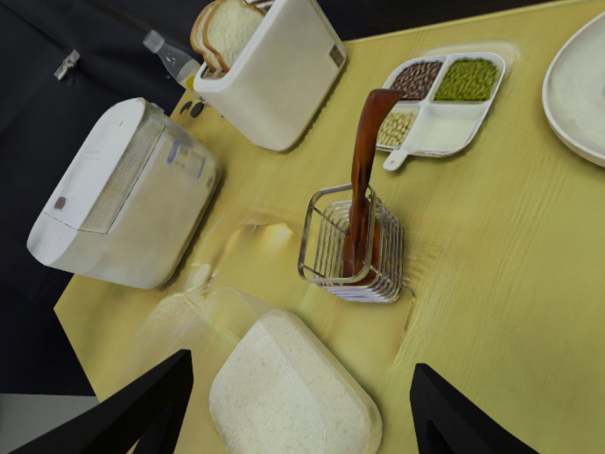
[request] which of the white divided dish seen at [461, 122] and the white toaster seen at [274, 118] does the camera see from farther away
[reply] the white toaster
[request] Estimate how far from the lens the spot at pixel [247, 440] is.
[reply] about 35.4 cm
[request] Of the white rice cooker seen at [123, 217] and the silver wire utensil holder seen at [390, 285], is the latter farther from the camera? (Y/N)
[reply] N
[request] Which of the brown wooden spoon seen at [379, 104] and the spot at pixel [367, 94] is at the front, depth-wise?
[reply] the brown wooden spoon seen at [379, 104]
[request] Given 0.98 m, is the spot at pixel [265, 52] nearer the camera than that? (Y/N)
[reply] Y
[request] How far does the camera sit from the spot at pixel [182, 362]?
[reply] about 9.5 cm
